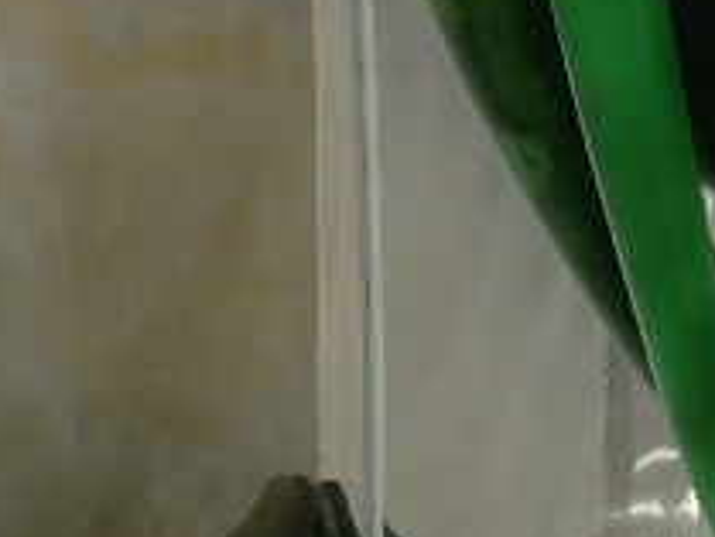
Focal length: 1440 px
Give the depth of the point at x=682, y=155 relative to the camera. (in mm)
About 243 mm
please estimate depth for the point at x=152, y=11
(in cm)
About 24.8 cm
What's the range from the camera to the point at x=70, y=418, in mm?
About 244 mm
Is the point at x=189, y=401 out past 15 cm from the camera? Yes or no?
Yes
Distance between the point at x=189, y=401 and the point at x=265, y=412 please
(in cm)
About 1.9 cm
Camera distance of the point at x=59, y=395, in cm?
About 24.2 cm
